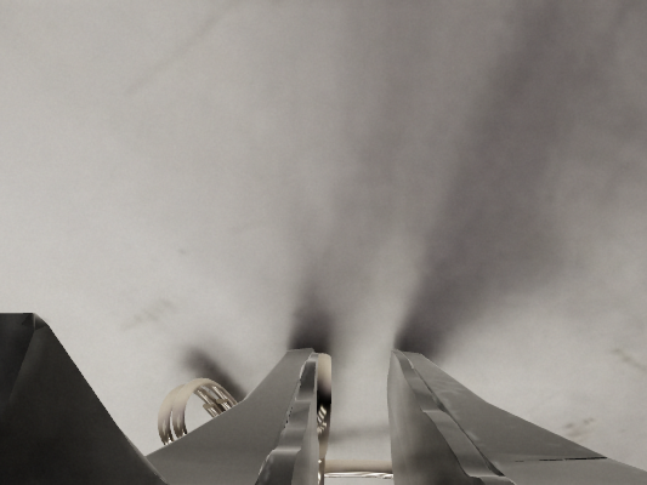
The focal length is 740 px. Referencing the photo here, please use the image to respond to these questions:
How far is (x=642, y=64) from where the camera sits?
95 mm

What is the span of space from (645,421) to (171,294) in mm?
97

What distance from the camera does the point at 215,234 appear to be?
4.47 inches

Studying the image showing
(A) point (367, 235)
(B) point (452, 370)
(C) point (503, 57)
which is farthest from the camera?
(B) point (452, 370)

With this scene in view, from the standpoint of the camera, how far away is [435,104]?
99 millimetres

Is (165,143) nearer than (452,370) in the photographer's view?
Yes

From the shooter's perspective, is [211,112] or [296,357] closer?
[211,112]

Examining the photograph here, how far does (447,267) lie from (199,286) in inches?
1.58

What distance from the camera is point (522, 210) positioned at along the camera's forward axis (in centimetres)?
11.1

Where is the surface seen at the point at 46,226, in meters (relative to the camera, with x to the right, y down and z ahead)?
(-0.042, -0.002, 0.112)

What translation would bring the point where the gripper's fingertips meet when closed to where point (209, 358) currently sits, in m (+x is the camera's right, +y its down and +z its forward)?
(-0.025, 0.004, 0.006)

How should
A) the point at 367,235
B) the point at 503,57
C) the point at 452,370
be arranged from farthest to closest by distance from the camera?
the point at 452,370, the point at 367,235, the point at 503,57

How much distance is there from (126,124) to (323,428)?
5.9 centimetres

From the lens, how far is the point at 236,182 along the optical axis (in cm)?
10.7

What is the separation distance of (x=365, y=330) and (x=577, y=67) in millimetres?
57

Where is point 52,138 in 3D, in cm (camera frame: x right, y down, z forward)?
(-3.7, -1.4, 10.2)

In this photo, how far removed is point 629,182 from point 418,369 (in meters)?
0.041

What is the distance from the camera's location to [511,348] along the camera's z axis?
0.133 m

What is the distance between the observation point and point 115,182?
10.7 centimetres

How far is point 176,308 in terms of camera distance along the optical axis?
0.125 m

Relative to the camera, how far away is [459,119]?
100mm

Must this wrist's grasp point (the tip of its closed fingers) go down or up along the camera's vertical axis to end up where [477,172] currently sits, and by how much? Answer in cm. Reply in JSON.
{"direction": "up", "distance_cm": 2.6}

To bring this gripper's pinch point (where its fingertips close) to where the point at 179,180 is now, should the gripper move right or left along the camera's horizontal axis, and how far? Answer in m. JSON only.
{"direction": "left", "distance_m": 0.025}

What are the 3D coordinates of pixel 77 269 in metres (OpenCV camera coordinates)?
(-0.039, 0.004, 0.118)

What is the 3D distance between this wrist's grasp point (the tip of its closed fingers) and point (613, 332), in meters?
0.047
